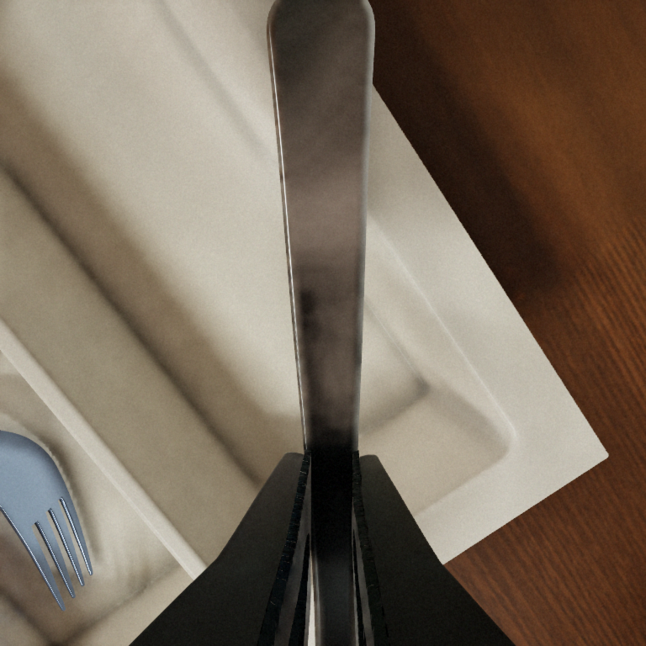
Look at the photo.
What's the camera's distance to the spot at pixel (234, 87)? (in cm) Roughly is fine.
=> Around 17 centimeters.
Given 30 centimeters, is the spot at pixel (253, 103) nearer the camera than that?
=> Yes.
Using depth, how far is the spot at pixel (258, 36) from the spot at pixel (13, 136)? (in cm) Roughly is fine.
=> Around 10 centimeters.
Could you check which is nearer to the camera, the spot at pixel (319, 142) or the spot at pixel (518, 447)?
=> The spot at pixel (319, 142).
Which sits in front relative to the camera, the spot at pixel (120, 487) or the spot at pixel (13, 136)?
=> The spot at pixel (120, 487).
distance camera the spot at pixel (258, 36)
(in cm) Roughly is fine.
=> Around 14 centimeters.
